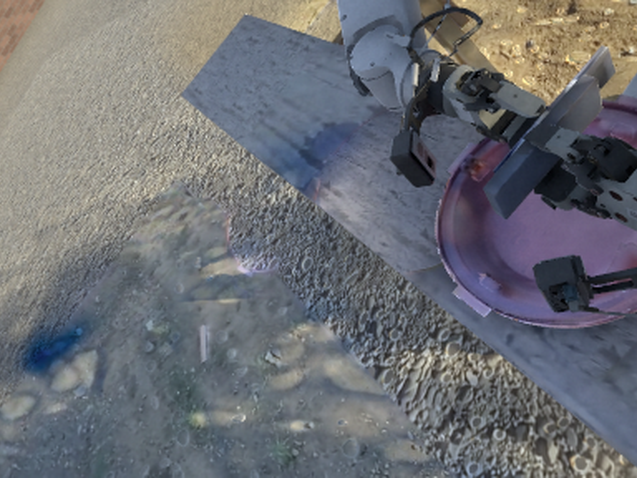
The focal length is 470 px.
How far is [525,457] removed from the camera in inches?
46.08

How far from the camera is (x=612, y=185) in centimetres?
38.8

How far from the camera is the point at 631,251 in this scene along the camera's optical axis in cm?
53.2

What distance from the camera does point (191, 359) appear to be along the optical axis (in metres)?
2.04

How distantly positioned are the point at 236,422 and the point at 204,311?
1.836 feet

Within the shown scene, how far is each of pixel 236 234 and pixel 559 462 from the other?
5.151ft

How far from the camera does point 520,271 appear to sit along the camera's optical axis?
0.60 metres

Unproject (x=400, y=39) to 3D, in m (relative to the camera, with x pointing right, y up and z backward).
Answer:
(0.098, 0.240, -0.567)

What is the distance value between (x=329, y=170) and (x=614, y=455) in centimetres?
91.7

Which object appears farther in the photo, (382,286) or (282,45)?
(382,286)

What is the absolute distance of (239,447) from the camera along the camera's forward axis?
1.69 m

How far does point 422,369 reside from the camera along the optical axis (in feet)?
4.67

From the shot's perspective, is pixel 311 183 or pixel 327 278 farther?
pixel 327 278

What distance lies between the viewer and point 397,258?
71.7 centimetres

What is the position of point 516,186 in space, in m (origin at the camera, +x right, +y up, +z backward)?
(0.196, 0.052, -0.467)

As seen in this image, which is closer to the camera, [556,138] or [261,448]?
[556,138]

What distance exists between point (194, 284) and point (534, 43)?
1736 mm
